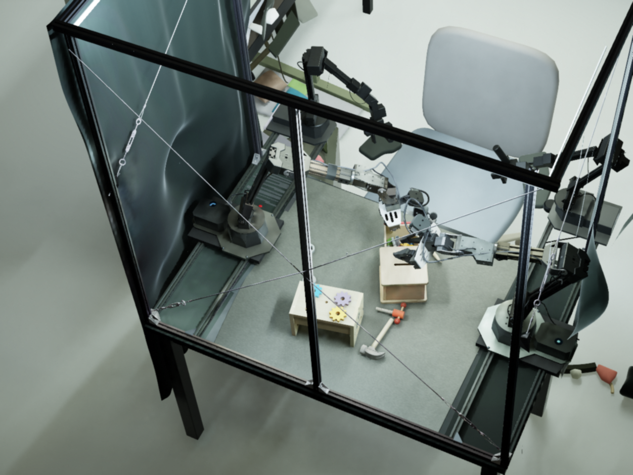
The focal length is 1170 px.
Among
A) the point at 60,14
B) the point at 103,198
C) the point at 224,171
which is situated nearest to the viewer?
the point at 60,14

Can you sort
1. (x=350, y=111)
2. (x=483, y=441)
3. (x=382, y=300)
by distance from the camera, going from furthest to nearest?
(x=350, y=111) > (x=382, y=300) > (x=483, y=441)

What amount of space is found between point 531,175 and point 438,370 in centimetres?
132.5

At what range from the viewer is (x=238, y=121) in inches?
153.02

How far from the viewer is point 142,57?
2649 mm

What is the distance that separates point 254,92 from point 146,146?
2.768ft

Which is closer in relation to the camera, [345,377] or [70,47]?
[70,47]

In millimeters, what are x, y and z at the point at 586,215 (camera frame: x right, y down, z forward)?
(886, -71, 3832)

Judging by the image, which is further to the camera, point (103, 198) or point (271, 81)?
point (271, 81)

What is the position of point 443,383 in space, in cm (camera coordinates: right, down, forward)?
(38.8, 44.5, 355.6)

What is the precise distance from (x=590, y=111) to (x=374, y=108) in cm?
159.5

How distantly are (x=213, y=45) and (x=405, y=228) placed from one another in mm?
868

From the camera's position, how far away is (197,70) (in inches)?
102.18

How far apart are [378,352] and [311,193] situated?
0.693 metres

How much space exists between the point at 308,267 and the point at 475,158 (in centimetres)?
75.2

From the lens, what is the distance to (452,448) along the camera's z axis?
3427 mm

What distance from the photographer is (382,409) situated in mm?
3492

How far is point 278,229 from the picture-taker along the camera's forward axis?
3.899m

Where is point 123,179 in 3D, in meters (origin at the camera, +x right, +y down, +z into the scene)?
(-0.543, -0.162, 3.280)

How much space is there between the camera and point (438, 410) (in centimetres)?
350.1

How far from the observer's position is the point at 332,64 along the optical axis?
153.69 inches

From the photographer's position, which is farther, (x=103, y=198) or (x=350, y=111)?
(x=350, y=111)

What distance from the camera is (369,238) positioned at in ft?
12.804
